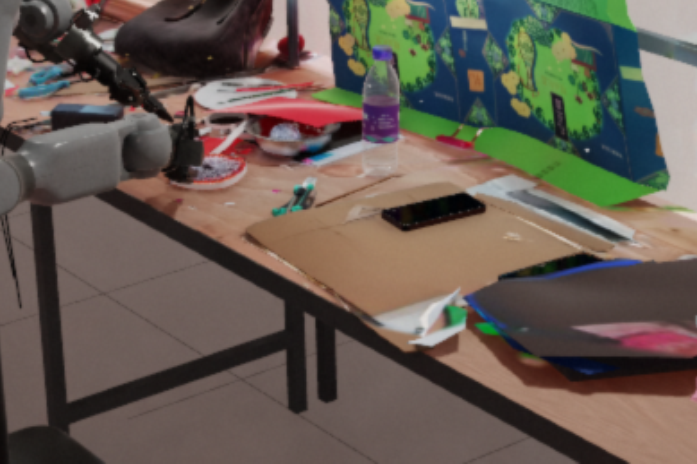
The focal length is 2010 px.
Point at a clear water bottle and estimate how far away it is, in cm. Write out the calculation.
Location: (384, 111)
Edge pixels: (380, 61), (380, 175)
Apparent size = 175 − 61 = 114 px
Physical size ≈ 20.0 cm
Distance from the camera = focal length × physical size / apparent size = 2010 × 20.0 / 114 = 352.6 cm
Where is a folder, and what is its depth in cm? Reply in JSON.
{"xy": [586, 269], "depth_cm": 301.7}
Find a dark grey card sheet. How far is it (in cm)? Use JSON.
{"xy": [615, 298], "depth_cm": 288.6}
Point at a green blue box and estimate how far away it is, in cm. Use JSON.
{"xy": [563, 85], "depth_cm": 337.1}
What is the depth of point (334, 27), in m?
3.88
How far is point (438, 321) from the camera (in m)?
2.88
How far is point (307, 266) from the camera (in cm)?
310.6
